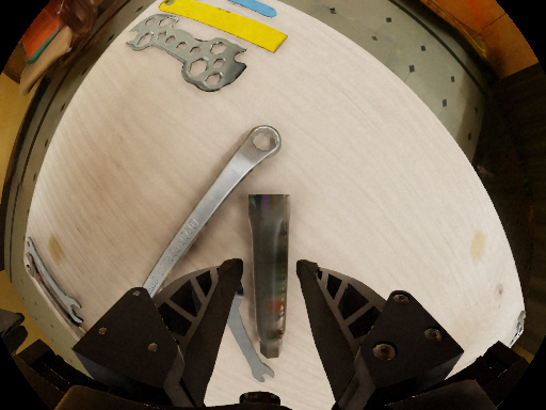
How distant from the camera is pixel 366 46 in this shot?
838 mm

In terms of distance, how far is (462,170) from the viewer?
14.0 centimetres

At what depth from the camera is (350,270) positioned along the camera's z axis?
141 millimetres

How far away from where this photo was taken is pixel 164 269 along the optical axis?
4.95 inches

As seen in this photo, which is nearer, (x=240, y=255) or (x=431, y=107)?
(x=240, y=255)

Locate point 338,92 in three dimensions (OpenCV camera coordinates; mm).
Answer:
(49, -84, 134)

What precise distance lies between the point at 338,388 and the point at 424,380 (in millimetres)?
27

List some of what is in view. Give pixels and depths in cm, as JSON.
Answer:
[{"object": "grey open end wrench", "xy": [237, 328], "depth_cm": 13.7}, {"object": "multi hole flat spanner", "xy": [237, 68], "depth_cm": 12.8}, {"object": "grey long tube spanner", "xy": [272, 329], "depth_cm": 12.0}, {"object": "silver ring wrench", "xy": [244, 160], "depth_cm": 11.8}]

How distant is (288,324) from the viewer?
0.467 ft

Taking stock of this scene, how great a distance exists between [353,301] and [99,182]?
0.196 m

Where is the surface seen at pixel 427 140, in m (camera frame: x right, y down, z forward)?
(0.132, -0.055, 0.138)

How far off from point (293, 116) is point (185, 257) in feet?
0.413

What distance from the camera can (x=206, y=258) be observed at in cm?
13.8

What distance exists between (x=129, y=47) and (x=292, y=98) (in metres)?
0.172

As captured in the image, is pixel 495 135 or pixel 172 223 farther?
pixel 495 135

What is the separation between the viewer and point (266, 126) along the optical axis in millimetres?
125

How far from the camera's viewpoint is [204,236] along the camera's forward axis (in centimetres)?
13.7

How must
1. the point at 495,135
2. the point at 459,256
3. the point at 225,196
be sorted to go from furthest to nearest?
the point at 495,135, the point at 459,256, the point at 225,196
